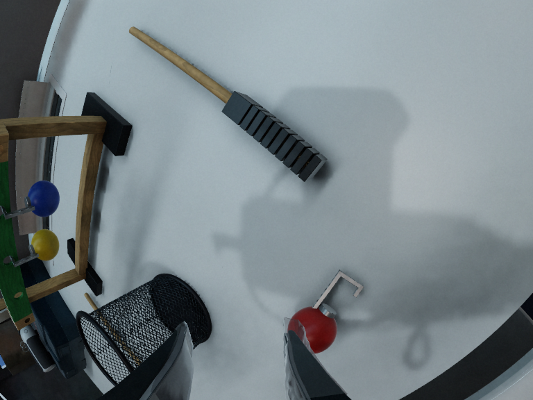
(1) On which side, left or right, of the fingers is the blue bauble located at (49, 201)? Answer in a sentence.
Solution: To bring the tool in line with the blue bauble located at (49, 201), nudge it left.
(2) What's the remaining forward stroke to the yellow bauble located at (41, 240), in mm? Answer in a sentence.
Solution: To be level with the yellow bauble located at (41, 240), the gripper must still advance 100 mm.
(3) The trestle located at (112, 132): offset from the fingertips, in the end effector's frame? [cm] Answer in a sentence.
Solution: In the end effector's own frame, reaching the trestle located at (112, 132) takes a move of 13.6 cm to the left, 8.6 cm up and 15.7 cm forward.
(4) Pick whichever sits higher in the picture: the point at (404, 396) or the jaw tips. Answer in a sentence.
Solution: The jaw tips are higher in the picture.
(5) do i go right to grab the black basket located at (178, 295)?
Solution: nope
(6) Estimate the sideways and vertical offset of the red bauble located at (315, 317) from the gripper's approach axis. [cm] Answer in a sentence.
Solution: The alignment correction needed for the red bauble located at (315, 317) in the gripper frame is 4.4 cm to the right and 3.0 cm down.
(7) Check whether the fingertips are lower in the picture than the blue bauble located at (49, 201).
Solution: Yep.
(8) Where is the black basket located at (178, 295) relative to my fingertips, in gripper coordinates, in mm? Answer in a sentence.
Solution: The fingertips will meet the black basket located at (178, 295) after a gripper-frame move of 72 mm to the left, 74 mm down and 124 mm forward.
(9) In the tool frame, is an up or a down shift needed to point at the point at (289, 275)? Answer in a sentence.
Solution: In the gripper's own frame, pointing straight at the point at (289, 275) requires the gripper to move down.
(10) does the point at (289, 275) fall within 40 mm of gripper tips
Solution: nope
